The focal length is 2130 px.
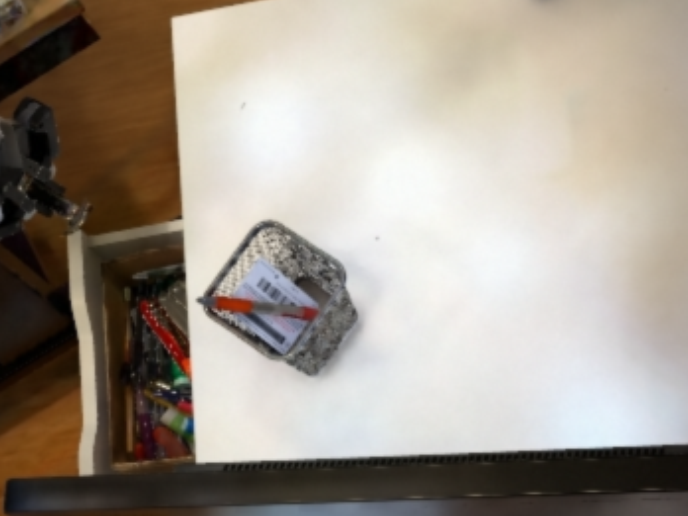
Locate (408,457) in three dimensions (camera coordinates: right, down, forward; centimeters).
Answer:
(4.3, 13.4, 142.9)

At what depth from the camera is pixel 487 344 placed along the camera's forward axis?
1.816 meters

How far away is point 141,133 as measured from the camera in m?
2.809

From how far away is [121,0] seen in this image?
9.458 ft

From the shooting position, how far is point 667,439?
1.751 metres

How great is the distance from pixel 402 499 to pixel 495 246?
1.758 ft

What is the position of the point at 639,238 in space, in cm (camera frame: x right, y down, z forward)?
(25.0, -1.7, 181.2)

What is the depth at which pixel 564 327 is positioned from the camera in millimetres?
1804

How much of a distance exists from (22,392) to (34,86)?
0.430m

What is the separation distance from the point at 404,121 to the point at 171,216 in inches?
35.52

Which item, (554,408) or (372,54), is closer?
(554,408)

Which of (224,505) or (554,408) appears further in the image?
(554,408)

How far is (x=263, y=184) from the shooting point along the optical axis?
1.918 m

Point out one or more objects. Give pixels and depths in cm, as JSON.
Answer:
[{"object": "red pocket knife", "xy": [178, 344], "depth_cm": 224.1}, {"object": "grey mesh pen holder", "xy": [319, 343], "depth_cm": 179.4}]

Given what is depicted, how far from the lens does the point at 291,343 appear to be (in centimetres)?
185.5

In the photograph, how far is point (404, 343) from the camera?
6.022 ft

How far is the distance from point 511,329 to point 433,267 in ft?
0.294

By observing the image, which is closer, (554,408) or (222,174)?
(554,408)
